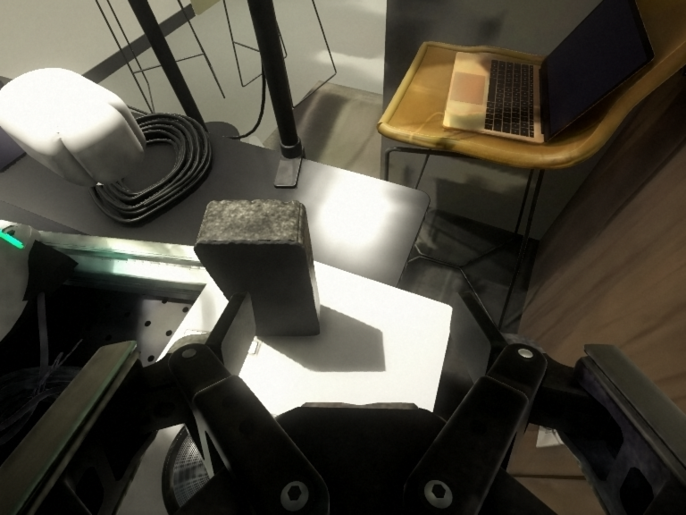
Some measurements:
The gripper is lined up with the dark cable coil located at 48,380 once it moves 237 millimeters to the left and 116 millimeters down.
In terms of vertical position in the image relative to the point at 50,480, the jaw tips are further up.
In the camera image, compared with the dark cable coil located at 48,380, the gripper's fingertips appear higher.
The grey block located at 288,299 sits 57 millimeters from the gripper's fingertips.
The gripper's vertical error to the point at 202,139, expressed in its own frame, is 44 millimeters up.
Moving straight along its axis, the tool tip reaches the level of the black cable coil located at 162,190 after 265 millimeters.
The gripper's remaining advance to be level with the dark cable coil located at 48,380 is 68 millimeters.
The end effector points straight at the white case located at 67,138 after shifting 291 millimeters to the left and 54 millimeters up.
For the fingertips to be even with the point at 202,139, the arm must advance 371 millimeters.
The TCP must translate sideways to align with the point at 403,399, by 38 millimeters to the right.
